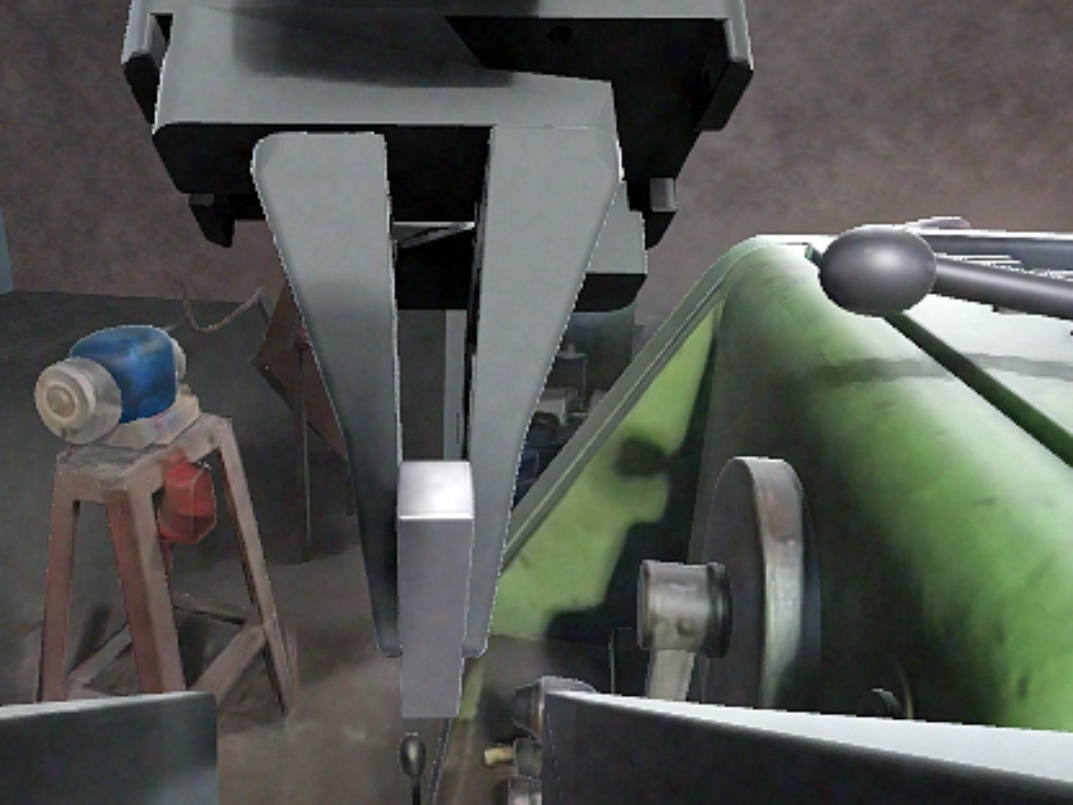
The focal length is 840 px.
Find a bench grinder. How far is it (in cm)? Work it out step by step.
Location: (137, 414)
Endpoints: (36, 387), (188, 387)
Size in pixels = 188 - 36 = 152 px
Real size: about 26.2 cm
Distance from the camera = focal length * real size / size in pixels = 840 * 26.2 / 152 = 144.8 cm
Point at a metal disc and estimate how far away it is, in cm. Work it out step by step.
Location: (692, 623)
Endpoints: (637, 630), (731, 630)
Size in pixels = 731 - 637 = 94 px
Real size: about 4.7 cm
Distance from the camera = focal length * real size / size in pixels = 840 * 4.7 / 94 = 42.0 cm
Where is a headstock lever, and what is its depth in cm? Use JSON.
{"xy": [883, 269], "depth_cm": 29.7}
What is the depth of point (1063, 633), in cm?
21.6
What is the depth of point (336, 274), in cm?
12.3
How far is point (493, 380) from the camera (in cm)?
12.3
